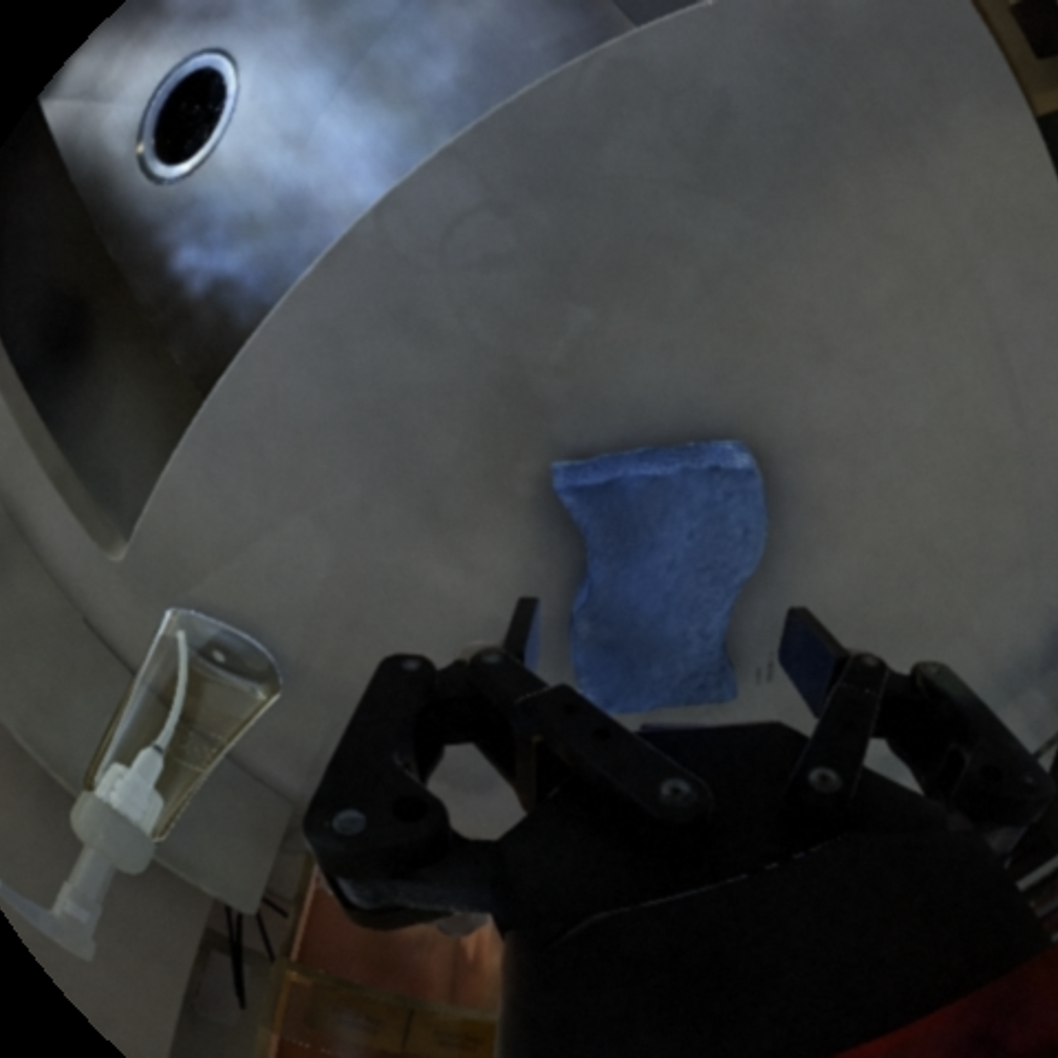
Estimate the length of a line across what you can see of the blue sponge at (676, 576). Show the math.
True span ≈ 6.3 cm
Endpoints: (580, 586), (755, 568)
Apparent span = sqrt((755 - 580)^2 + (586 - 568)^2) = 176 px
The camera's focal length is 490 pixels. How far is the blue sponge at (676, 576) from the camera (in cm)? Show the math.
Depth = focal length * true span / apparent span = 490 * 6.3 / 176 = 17.5 cm
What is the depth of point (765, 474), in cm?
16.7
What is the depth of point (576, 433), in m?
0.158
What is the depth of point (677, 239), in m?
0.128
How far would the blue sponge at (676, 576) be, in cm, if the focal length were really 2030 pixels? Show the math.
Depth = focal length * true span / apparent span = 2030 * 6.3 / 176 = 72.7 cm
